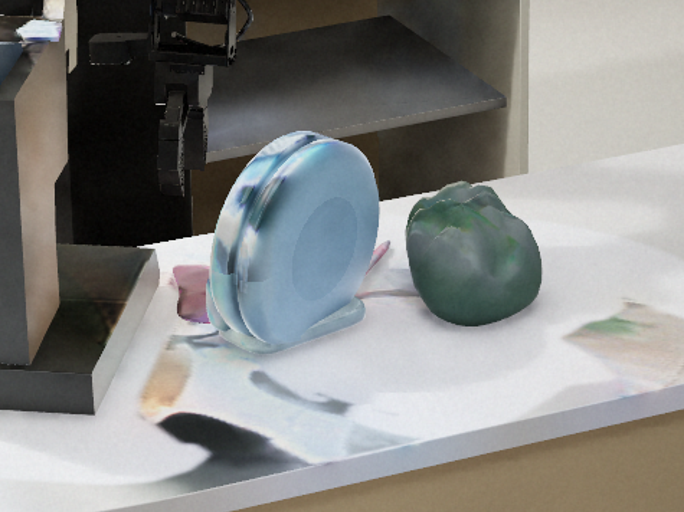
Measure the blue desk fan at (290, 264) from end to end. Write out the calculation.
Physical span ≈ 25.7 cm
Opposite edges: (277, 352), (311, 131)
Apparent span = √((311 - 277)² + (352 - 131)²) = 224 px
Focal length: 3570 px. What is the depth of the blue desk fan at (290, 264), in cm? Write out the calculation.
Depth = focal length · physical span / apparent span = 3570 · 25.7 / 224 = 409.6 cm
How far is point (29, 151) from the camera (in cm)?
392.4
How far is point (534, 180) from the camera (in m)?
4.575
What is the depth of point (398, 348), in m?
4.121
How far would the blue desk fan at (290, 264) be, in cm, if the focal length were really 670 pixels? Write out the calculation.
Depth = focal length · physical span / apparent span = 670 · 25.7 / 224 = 76.9 cm
